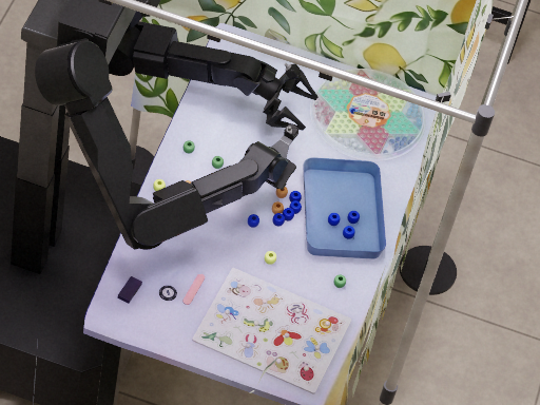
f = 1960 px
**depth of the blue storage tray seen at (355, 185)
In feet, please. Number only.**
15.1

**In three-dimensional space, how far apart are the dark rectangular block seen at (129, 291) and the spot at pixel (51, 23)? In feet, please. Number only.**
2.0

**From the camera, how far is the white picture board seen at (239, 323)? In feet, please. Number only.**
14.1

